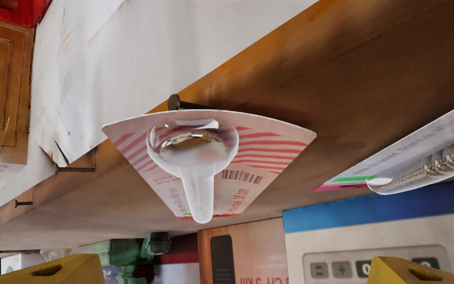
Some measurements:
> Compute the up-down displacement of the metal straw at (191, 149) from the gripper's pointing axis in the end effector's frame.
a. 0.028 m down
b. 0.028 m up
b. 0.028 m up
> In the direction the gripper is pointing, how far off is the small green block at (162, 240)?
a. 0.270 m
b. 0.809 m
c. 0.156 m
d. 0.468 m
a. 0.270 m
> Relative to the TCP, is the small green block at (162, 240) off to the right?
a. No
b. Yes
a. No
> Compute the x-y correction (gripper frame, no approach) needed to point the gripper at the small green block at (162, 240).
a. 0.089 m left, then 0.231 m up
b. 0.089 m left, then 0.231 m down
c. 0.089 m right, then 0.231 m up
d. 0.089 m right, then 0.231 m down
b. 0.089 m left, then 0.231 m down
